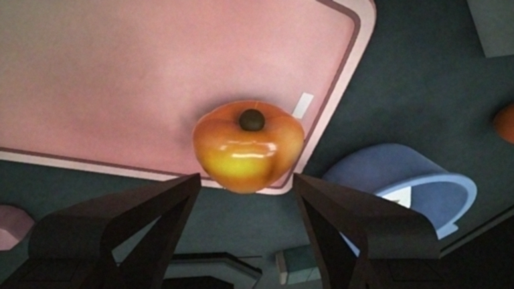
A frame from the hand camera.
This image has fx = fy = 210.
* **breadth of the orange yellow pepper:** 5.0 cm
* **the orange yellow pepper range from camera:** 9.2 cm
